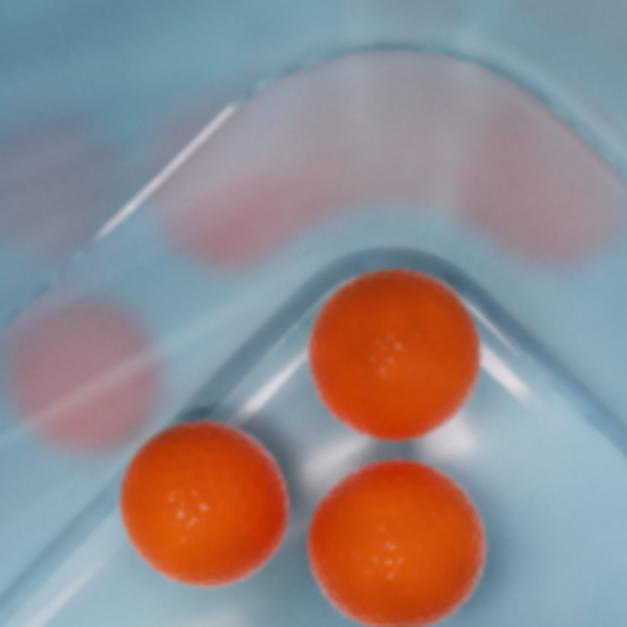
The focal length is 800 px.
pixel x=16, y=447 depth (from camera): 5.3 in.
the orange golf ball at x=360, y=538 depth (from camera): 6.8 in.
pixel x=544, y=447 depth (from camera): 8.5 in.
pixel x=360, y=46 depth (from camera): 3.9 in.
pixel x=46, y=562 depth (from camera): 8.9 in.
